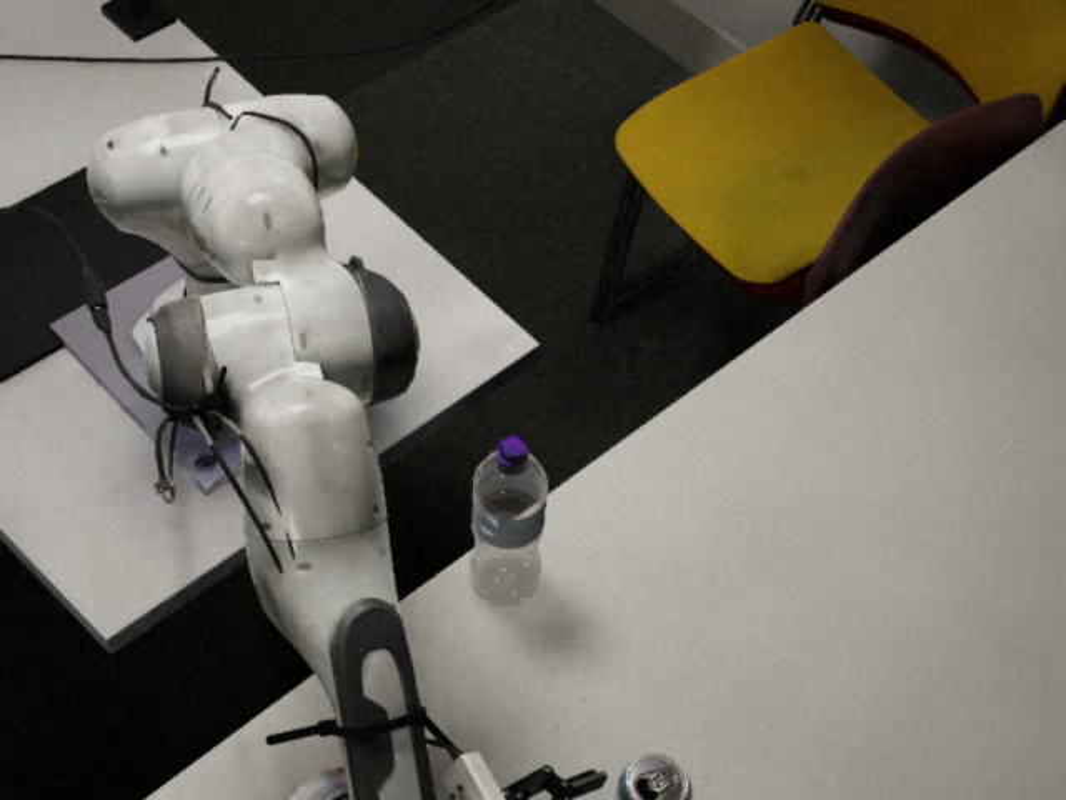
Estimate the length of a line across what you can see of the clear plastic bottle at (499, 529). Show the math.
True size ≈ 6.9 cm
Endpoints: (473, 528), (542, 531)
Apparent size = √((542 - 473)² + (531 - 528)²) = 69 px
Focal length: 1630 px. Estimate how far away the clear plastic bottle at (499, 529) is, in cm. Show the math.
Distance = focal length × true size / apparent size = 1630 × 6.9 / 69 = 163.0 cm
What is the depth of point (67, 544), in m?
1.710
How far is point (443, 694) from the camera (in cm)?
164.2
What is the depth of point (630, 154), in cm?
247.6
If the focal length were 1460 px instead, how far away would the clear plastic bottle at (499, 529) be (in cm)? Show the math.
Distance = focal length × true size / apparent size = 1460 × 6.9 / 69 = 146.0 cm
